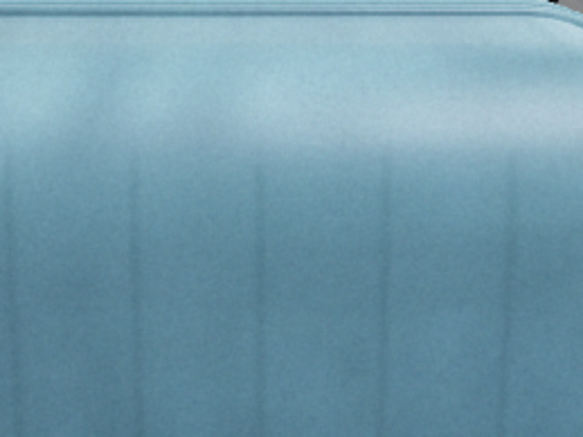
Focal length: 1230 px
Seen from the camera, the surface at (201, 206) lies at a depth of 9 centimeters.
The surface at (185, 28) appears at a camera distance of 11 centimeters.
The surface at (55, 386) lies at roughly 10 centimeters from the camera.
